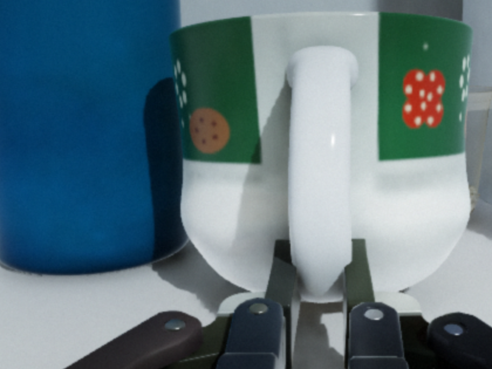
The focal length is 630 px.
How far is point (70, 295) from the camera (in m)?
0.25
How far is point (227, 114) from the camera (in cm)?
20.9
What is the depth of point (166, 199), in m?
0.29
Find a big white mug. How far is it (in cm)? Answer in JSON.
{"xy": [301, 165], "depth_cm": 16.6}
